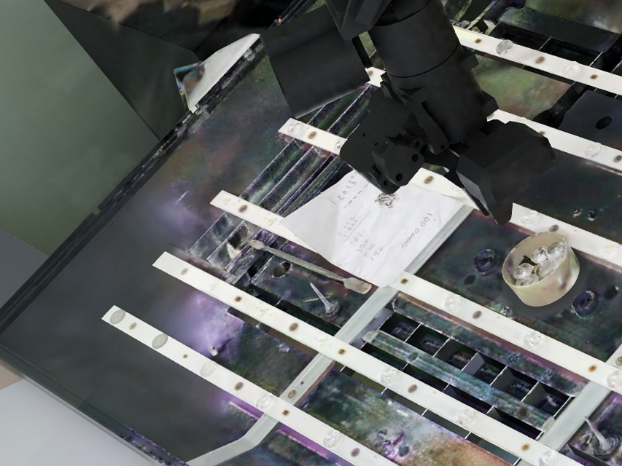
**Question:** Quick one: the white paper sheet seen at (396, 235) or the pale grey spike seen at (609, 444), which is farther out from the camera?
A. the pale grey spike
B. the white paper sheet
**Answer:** B. the white paper sheet

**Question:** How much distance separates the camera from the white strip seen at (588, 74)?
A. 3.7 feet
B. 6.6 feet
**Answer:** B. 6.6 feet

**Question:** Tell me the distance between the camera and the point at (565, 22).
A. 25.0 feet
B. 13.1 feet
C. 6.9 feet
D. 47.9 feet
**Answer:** C. 6.9 feet

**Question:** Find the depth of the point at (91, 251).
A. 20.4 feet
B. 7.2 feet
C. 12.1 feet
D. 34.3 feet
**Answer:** B. 7.2 feet

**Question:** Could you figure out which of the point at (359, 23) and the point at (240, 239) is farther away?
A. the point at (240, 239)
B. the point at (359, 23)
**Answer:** A. the point at (240, 239)

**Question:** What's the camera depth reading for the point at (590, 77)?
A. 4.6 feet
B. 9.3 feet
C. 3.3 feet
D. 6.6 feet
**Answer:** D. 6.6 feet

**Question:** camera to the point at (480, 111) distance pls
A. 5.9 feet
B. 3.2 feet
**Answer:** A. 5.9 feet

